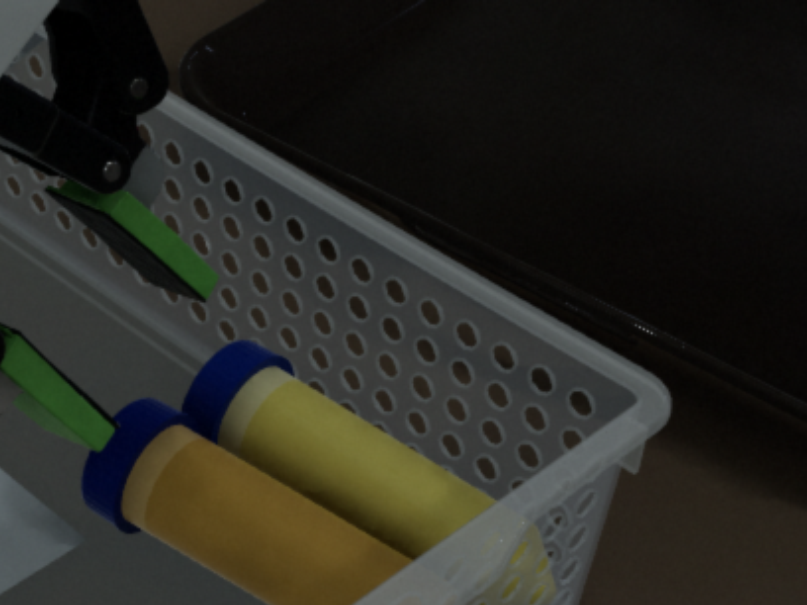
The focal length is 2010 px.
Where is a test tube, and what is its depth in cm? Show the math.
Pixel: (198, 485)
Endpoints: (231, 582), (288, 486)
Span in pixels = √((288 - 231)² + (582 - 486)²) = 112 px
Actual span ≈ 2.8 cm
Distance = focal length × actual span / span in pixels = 2010 × 2.8 / 112 = 50.2 cm
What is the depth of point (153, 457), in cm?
50.4
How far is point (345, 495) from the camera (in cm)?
50.8
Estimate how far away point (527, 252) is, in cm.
62.3
